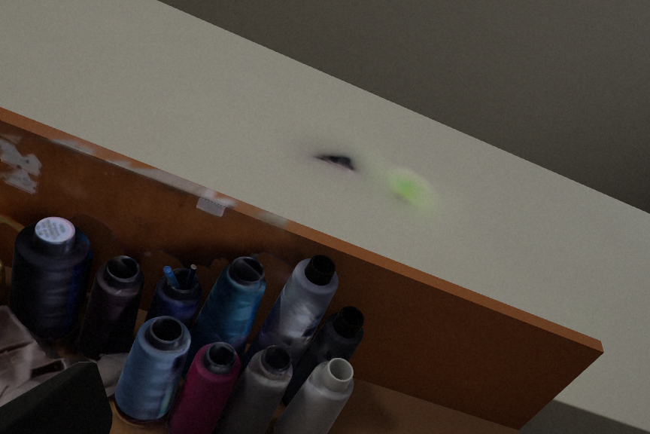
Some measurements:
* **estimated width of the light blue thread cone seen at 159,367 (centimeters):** 5
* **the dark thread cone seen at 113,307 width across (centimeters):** 5
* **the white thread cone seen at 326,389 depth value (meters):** 0.60
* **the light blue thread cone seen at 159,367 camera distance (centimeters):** 56
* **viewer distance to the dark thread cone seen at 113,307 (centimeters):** 58
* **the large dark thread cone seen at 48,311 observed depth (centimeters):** 60
